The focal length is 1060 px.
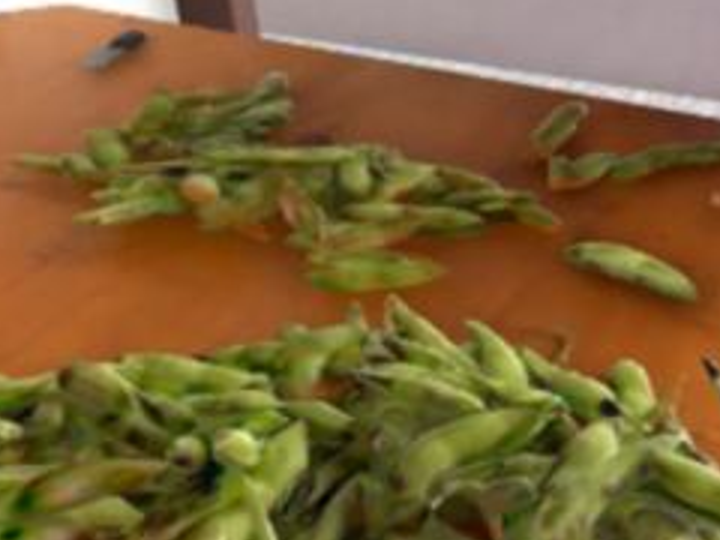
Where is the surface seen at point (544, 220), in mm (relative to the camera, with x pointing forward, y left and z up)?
(350, -61, 16)

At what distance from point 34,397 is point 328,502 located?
0.281 ft

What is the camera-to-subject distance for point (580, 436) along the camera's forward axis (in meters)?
0.228

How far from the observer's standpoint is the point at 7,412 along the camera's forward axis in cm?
28.6

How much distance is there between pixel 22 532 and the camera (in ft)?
0.781

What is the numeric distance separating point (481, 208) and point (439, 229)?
16 millimetres

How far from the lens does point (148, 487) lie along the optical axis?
261 millimetres

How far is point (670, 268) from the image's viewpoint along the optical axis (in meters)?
0.317

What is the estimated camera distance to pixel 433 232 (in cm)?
35.2

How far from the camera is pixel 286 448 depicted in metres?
0.252

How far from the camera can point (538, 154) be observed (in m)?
0.386

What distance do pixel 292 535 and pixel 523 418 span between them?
0.060m

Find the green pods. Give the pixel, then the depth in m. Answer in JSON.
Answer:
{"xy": [367, 229], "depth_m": 0.345}

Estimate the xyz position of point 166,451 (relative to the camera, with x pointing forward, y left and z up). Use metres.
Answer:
(0.248, 0.045, -0.043)
